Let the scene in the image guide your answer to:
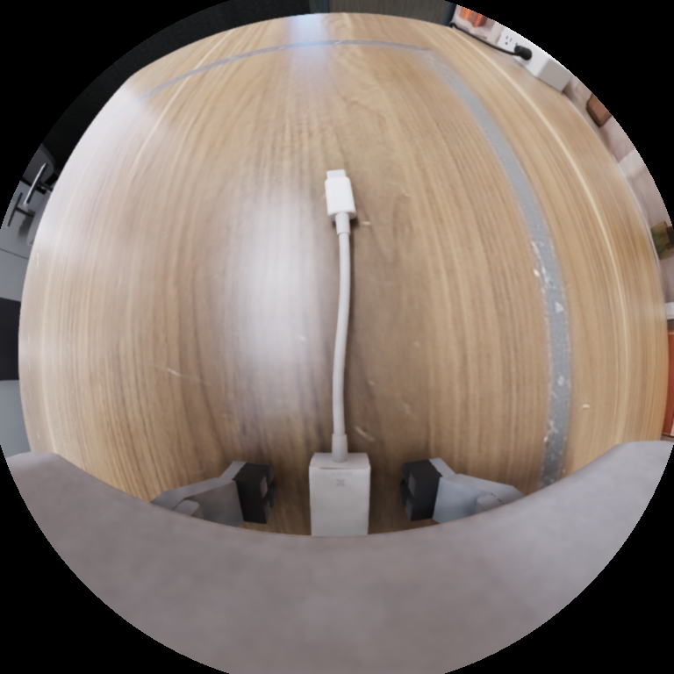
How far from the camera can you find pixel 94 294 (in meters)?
0.092

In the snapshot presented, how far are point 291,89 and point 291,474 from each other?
0.220 meters

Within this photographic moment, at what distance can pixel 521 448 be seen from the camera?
8.4 cm

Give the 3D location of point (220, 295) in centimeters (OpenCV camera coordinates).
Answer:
(-4.7, -1.7, 9.0)

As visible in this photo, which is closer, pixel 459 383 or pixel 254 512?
pixel 254 512

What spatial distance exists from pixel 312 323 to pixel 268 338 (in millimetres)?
18

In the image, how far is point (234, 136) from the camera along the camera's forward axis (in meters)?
0.097

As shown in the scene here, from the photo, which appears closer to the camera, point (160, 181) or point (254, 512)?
point (254, 512)

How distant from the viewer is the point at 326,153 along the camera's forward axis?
0.095 meters

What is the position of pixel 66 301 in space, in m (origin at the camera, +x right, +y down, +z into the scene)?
(-0.191, -0.025, 0.093)

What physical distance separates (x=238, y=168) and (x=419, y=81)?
6.01 inches

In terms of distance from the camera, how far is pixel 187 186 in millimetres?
95

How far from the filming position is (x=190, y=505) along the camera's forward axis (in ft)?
0.144

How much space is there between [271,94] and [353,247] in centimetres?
13.6

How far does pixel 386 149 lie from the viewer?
0.095m

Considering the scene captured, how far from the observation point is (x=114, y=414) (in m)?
0.087
